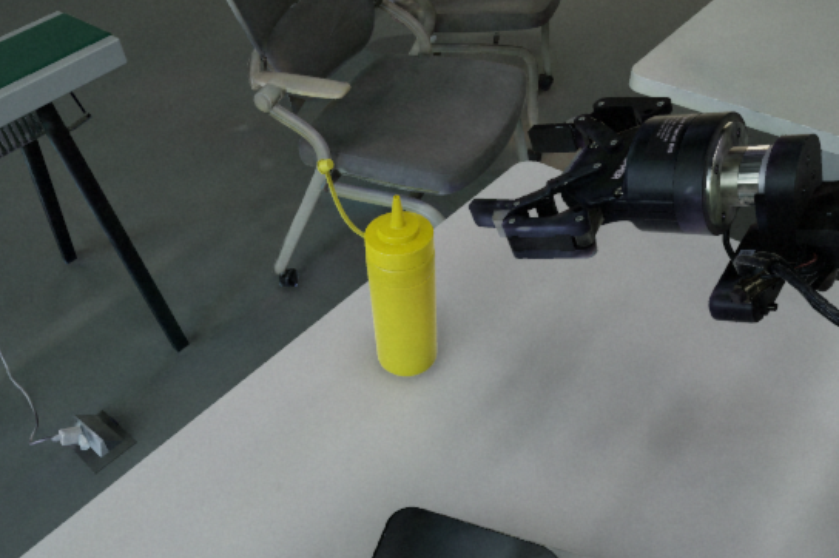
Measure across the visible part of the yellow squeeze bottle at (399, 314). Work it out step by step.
Actual size ≈ 6.0 cm
Edge pixels: (373, 316), (436, 312)
Size in the image = √((436 - 373)² + (316 - 312)²) = 63 px
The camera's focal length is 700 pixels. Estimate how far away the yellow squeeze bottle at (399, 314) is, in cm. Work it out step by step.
Depth = focal length × actual size / size in the image = 700 × 6.0 / 63 = 66.7 cm
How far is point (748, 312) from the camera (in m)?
0.45
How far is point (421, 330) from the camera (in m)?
0.68
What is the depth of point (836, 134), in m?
0.91
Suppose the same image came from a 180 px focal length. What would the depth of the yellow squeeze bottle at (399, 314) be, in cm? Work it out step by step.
Depth = focal length × actual size / size in the image = 180 × 6.0 / 63 = 17.1 cm
